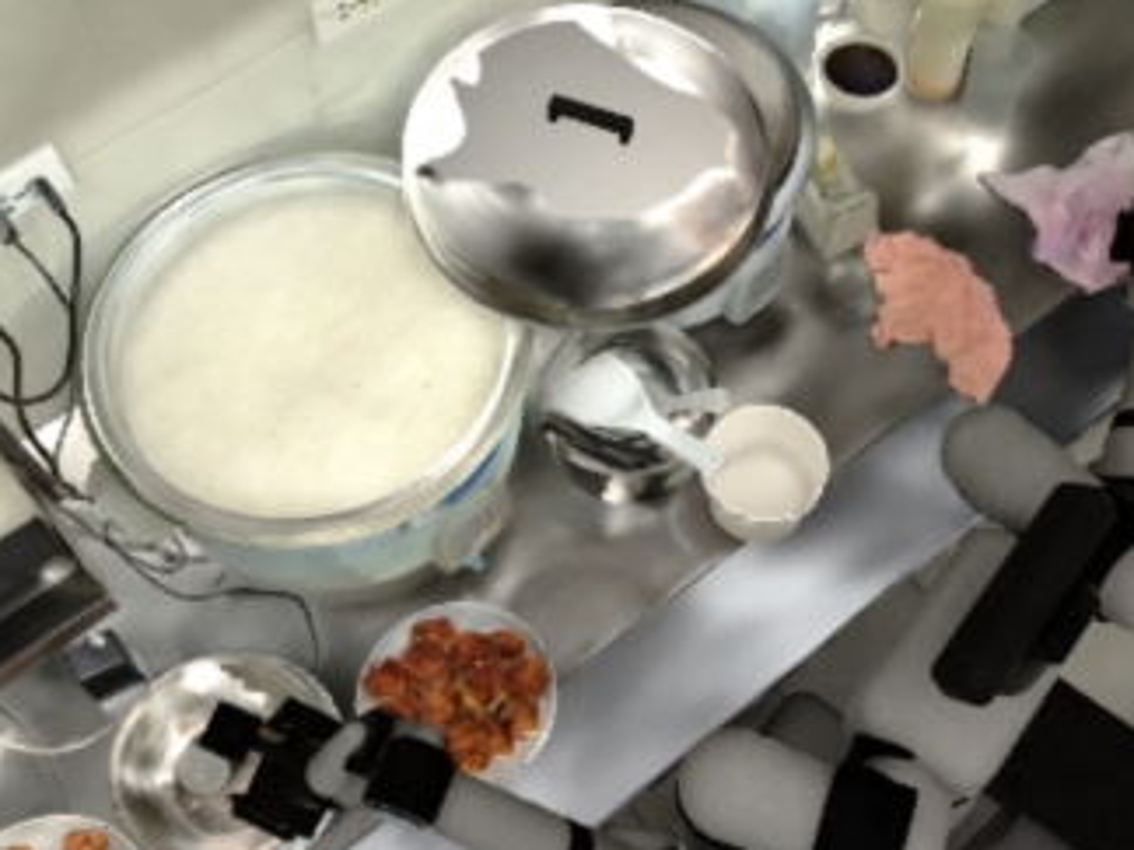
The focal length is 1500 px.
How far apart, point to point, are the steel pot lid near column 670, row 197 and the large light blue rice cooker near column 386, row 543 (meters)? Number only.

0.46

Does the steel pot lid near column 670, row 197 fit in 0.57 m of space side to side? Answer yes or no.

Yes.

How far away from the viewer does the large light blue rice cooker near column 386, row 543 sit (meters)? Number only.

1.53

